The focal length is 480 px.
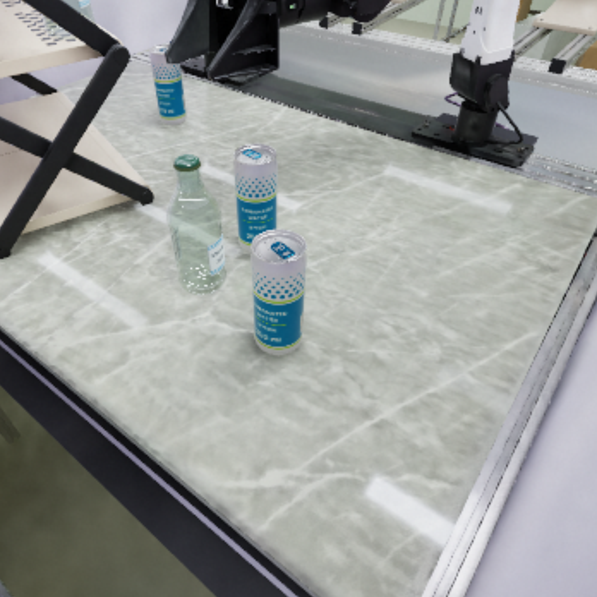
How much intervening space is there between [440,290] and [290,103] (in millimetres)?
607

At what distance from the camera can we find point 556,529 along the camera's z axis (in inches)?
10.30

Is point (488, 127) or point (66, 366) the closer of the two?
point (66, 366)

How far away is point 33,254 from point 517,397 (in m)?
0.626

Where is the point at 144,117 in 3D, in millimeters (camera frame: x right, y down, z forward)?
(-318, -370, 963)

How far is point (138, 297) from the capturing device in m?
0.580

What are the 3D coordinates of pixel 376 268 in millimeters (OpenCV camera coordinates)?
(99, -38, 636)

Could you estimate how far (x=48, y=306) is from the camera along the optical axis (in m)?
0.563

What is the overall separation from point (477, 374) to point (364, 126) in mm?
601

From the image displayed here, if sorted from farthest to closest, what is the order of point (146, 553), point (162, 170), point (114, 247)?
point (146, 553) → point (162, 170) → point (114, 247)

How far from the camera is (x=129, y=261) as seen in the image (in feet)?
2.066

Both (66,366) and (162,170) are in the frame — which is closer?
(66,366)

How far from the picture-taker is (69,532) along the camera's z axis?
4.054 ft

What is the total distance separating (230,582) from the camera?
1.378 feet

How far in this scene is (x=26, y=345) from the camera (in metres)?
0.516

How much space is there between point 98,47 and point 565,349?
64.5 cm

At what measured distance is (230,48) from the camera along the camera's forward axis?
521mm
